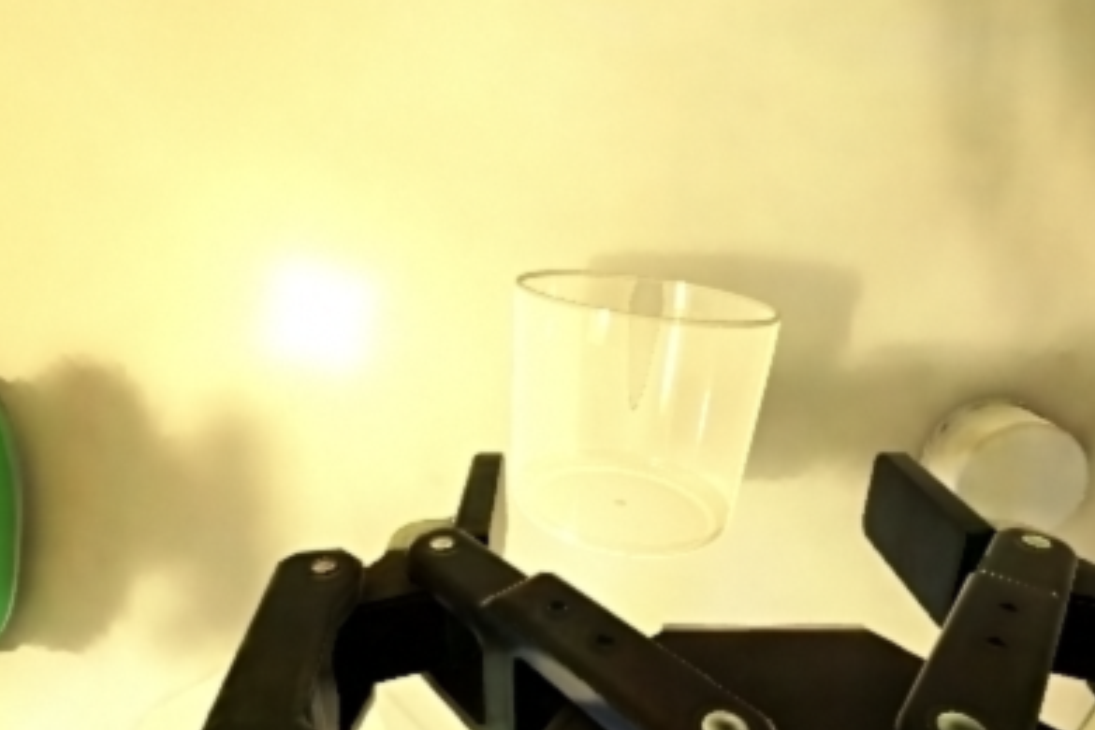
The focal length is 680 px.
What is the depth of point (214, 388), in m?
0.235
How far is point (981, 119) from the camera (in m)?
0.180
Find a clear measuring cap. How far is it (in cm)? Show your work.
Pixel: (638, 436)
Edges: (514, 398), (751, 432)
Apparent size = √((751 − 514)² + (432 − 398)²) = 239 px
Actual size ≈ 5.8 cm
Depth = focal length × actual size ÷ apparent size = 680 × 5.8 ÷ 239 = 16.5 cm
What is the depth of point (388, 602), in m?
0.109
